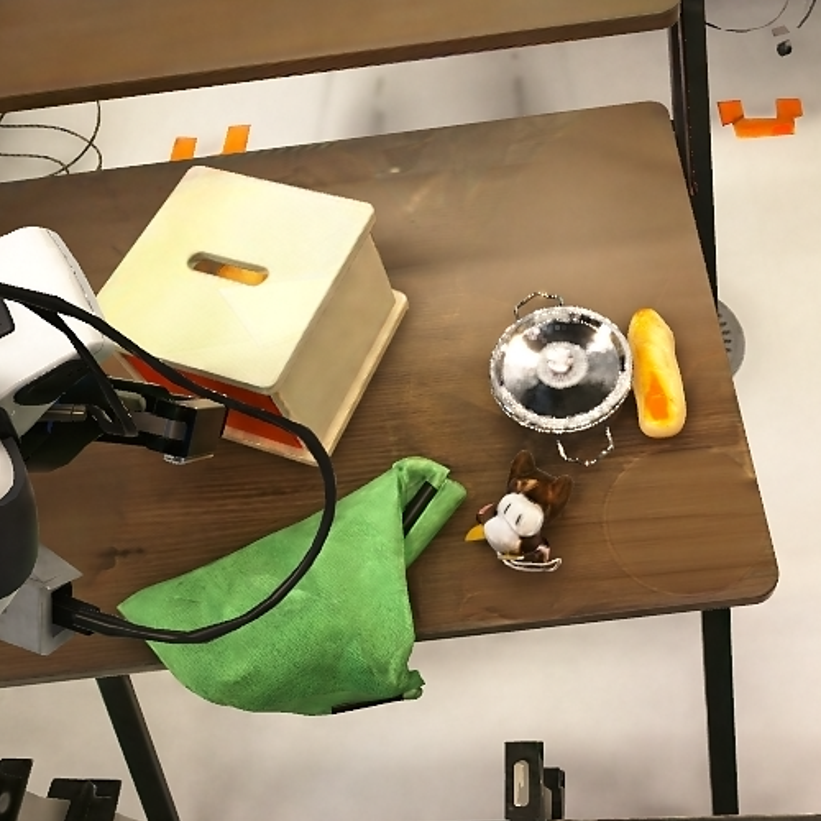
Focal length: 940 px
width of the silver pot lid in scene = 99 millimetres
camera depth of the silver pot lid = 631 millimetres
